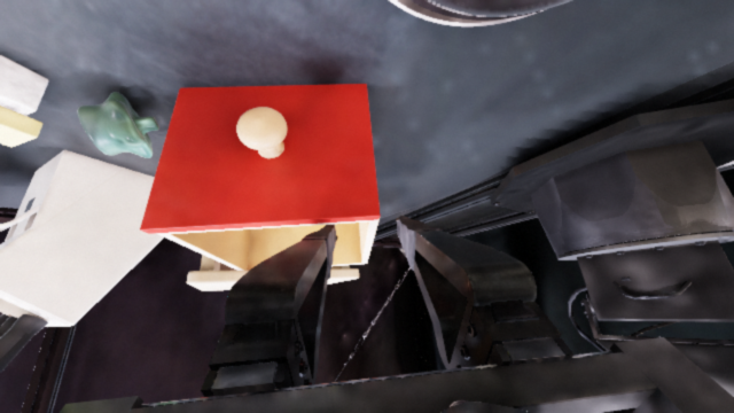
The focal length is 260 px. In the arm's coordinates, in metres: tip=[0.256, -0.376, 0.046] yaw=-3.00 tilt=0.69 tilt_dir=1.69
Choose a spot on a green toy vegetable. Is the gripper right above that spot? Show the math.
Green toy vegetable: pixel (117, 133)
Spot straight below the gripper: (362, 173)
Gap right in the picture ≈ -0.139 m
Gap up in the picture ≈ 0.014 m
Picture right, in the arm's axes = (cos(yaw), sin(yaw)) = (cos(-3.00), sin(-3.00)) = (-0.990, -0.141)
Picture up, in the arm's axes = (-sin(yaw), cos(yaw)) = (0.141, -0.990)
Move = gap right * picture right + gap up * picture up = -0.139 * (-0.990, -0.141) + 0.014 * (0.141, -0.990) = (0.140, 0.006) m
Goal = tip + move = (0.256, -0.376) + (0.140, 0.006) = (0.396, -0.370) m
Distance to move = sqrt(0.140^2 + 0.006^2) = 0.140 m
Lined up (within 0.02 m)? 0.140 >= 0.02, so no
